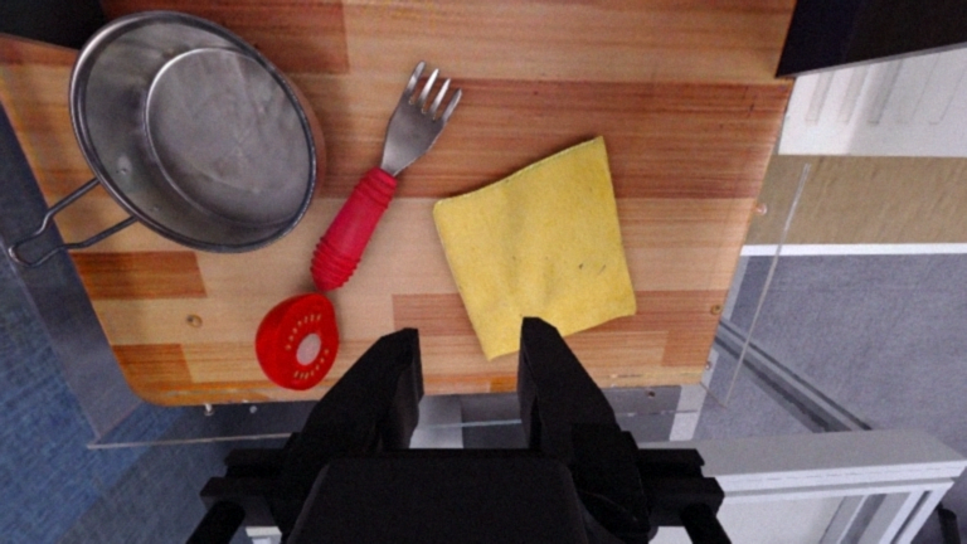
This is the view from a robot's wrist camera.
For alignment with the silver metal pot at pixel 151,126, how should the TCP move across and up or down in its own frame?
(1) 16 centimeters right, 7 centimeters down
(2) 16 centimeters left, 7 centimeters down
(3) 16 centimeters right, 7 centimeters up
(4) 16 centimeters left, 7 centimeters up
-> 4
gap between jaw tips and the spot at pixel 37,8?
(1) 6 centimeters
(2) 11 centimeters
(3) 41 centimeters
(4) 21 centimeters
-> 4
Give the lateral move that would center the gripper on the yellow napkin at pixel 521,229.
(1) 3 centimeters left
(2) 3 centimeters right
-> 2
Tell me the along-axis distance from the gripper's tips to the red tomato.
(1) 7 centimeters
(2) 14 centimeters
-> 1
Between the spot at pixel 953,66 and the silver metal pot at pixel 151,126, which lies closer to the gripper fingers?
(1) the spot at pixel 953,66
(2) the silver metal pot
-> 2
